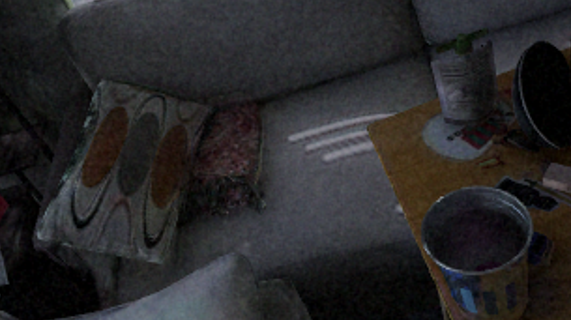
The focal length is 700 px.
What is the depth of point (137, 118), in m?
1.724
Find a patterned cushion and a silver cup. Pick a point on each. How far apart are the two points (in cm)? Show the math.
Patterned cushion: pixel (143, 163), depth ≈ 164.2 cm
Silver cup: pixel (467, 242), depth ≈ 70.6 cm
Gap in the image plane ≈ 48.2 cm
Depth gap = 164.2 − 70.6 = 93.6 cm
Distance = √(gap in the image plane² + depth gap²) = √(48.2² + 93.6²) = 105.3 cm
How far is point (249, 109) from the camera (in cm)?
184.1
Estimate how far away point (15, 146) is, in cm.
221.0
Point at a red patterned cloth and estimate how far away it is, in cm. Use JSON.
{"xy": [236, 124], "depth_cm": 182.0}
